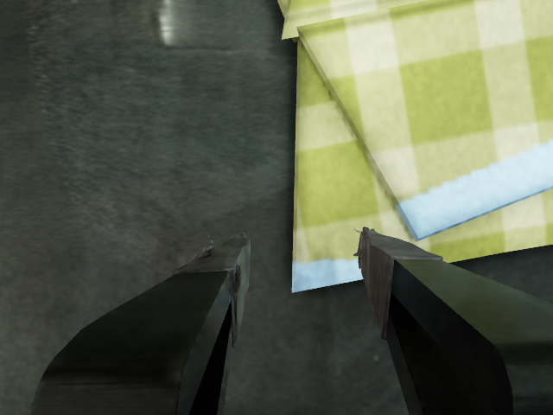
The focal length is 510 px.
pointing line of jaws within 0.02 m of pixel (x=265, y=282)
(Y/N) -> N
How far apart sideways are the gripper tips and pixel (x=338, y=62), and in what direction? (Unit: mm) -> 13 mm to the right.
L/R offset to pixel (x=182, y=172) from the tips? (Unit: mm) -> My estimate is 40 mm to the left.
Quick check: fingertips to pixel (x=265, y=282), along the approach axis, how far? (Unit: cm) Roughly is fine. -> 2 cm ahead.
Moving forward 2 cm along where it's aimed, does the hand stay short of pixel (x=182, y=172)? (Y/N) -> Y
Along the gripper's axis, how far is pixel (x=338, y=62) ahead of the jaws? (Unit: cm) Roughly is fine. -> Approx. 4 cm.
